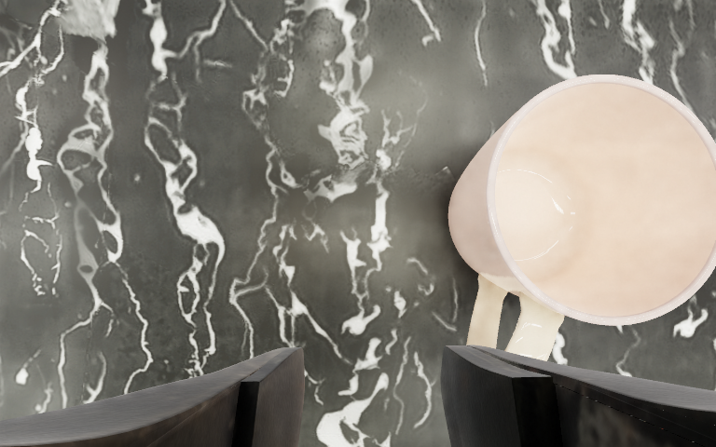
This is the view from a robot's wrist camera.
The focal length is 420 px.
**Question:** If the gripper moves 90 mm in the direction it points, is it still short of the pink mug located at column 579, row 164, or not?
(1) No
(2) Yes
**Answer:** 2

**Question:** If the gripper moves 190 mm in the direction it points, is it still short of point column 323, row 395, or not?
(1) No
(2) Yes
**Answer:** 1

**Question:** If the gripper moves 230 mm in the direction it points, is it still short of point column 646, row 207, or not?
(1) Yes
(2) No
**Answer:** 2

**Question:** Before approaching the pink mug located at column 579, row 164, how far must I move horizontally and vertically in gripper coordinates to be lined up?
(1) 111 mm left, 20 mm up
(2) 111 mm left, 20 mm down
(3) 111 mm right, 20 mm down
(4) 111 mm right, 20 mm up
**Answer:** 3

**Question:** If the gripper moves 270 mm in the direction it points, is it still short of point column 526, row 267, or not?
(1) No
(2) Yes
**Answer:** 1

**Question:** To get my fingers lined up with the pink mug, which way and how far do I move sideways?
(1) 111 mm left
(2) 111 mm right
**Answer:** 2

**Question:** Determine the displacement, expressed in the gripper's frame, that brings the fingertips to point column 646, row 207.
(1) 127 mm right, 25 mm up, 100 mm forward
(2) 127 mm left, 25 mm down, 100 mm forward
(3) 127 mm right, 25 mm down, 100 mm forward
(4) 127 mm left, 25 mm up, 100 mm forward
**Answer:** 3

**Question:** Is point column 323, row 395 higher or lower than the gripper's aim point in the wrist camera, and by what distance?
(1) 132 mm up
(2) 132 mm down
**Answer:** 2

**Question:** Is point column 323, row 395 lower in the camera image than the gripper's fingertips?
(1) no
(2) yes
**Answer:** 2

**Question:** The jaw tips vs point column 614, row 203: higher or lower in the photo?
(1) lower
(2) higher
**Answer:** 1

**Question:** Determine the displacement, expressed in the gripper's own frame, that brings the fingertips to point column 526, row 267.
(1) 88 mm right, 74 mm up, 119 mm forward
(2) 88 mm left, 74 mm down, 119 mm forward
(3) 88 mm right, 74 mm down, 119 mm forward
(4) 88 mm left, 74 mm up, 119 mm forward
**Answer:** 3

